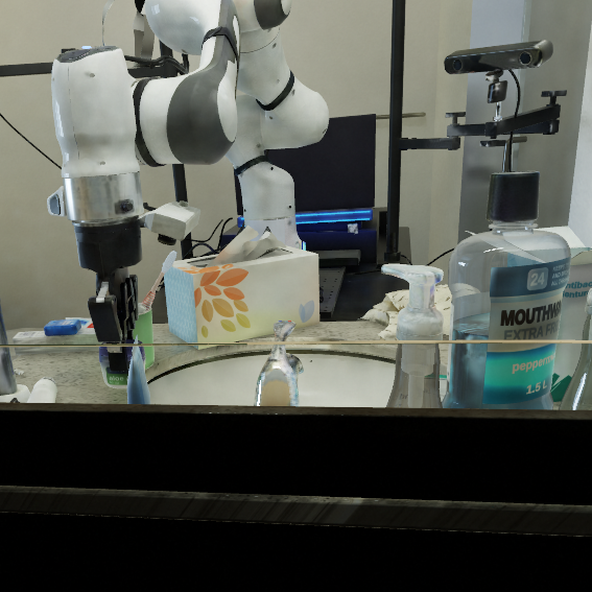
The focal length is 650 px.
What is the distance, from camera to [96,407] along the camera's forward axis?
57.1 centimetres

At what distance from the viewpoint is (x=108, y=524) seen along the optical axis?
596 millimetres

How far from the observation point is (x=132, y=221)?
0.719 m

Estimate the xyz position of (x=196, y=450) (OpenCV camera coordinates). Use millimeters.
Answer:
(-92, 141, 569)

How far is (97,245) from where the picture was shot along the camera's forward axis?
0.703 meters

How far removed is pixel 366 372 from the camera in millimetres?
1018

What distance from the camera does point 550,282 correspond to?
2.005 ft

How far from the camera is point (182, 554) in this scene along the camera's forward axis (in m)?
0.601

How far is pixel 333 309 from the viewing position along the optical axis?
1.346 m

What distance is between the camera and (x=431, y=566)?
0.590 metres

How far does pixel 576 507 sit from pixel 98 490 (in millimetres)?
423

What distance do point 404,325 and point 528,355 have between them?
124 millimetres

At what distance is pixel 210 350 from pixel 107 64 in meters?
0.469

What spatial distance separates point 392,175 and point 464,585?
122.3 cm

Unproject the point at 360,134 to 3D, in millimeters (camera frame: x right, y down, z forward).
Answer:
(152, -406, 1730)

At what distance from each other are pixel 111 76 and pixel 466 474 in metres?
0.519

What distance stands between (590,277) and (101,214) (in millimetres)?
534

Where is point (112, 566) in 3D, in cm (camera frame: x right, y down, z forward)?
(-18.5, 27.1, 60.8)
